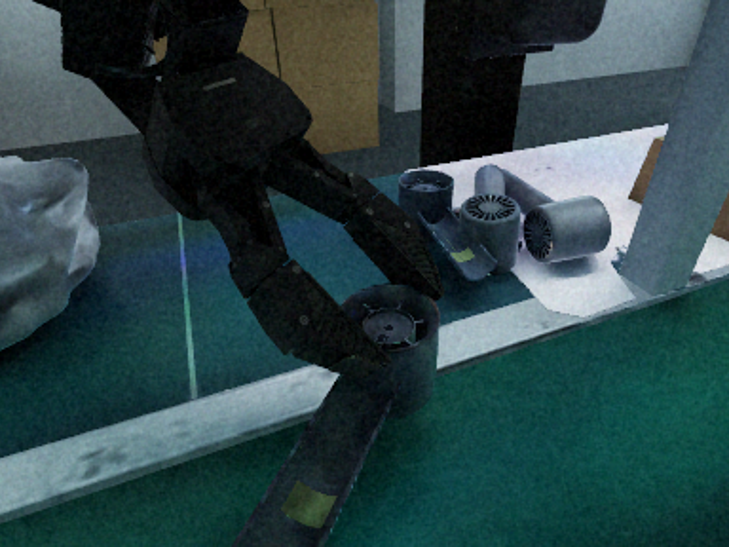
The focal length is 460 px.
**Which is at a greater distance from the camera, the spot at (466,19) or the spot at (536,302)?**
The spot at (466,19).

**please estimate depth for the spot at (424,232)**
49.8 centimeters.

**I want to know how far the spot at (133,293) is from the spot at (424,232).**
29.8 centimeters.

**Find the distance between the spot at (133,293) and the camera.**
45.3 centimeters.

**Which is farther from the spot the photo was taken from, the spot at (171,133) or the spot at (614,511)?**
The spot at (614,511).

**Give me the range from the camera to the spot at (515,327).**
38.5 centimeters.

